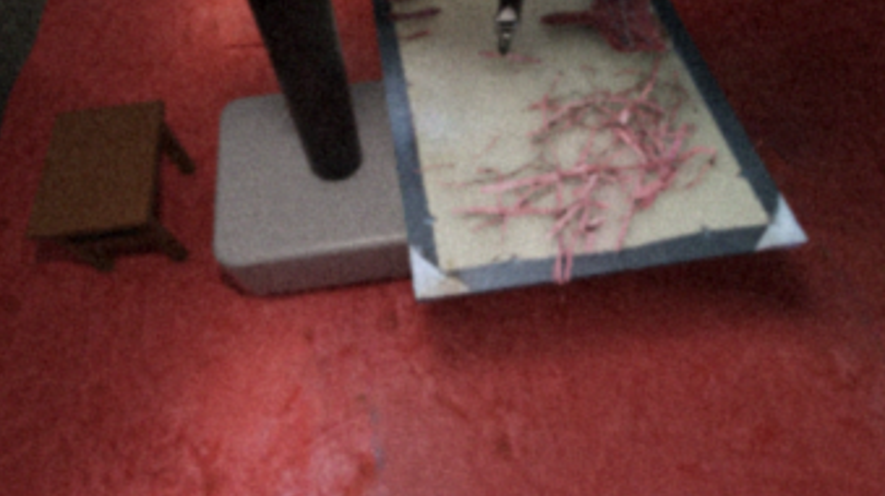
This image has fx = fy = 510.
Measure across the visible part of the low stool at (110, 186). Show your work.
True size ≈ 43.5 cm
Edges: (103, 271), (118, 104)
Size in pixels = √((118 − 103)² + (271 − 104)²) = 168 px
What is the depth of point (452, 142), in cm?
89.7
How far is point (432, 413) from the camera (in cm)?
117.3
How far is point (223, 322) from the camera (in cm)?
129.3
